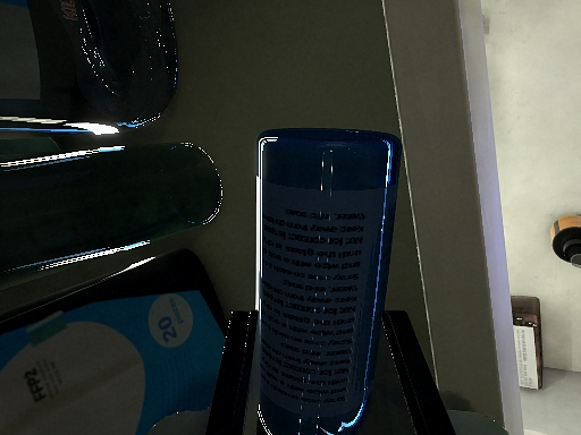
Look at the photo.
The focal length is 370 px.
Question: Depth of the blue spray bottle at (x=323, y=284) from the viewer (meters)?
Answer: 0.077 meters

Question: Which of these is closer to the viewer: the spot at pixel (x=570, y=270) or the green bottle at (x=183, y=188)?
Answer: The green bottle at (x=183, y=188)

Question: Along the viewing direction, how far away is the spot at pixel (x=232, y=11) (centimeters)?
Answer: 13.0 centimeters

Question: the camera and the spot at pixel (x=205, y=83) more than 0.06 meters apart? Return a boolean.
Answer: True

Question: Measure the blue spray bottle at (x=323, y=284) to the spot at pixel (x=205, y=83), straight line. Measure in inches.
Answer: 4.1 inches

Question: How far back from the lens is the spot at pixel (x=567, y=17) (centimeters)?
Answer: 48.1 centimeters

